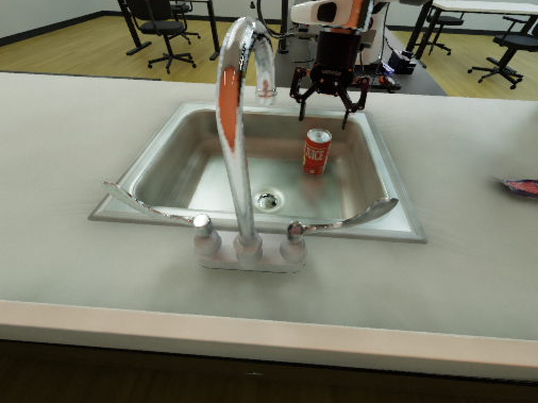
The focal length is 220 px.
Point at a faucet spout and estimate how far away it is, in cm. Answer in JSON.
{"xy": [231, 103], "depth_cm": 12.2}
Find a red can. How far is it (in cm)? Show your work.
Pixel: (315, 160)
Edge pixels: (313, 175), (320, 128)
Size in the image = √((320 − 313)² + (175 − 128)²) = 48 px
Actual size ≈ 11.1 cm
Distance from the camera = focal length × actual size ÷ size in the image = 220 × 11.1 ÷ 48 = 50.9 cm
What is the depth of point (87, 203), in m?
0.327
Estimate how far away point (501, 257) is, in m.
0.285
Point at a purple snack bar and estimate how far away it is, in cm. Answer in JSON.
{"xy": [520, 188], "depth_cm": 35.0}
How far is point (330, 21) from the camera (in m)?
0.324
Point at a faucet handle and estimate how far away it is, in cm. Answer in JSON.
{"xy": [201, 222], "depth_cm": 23.1}
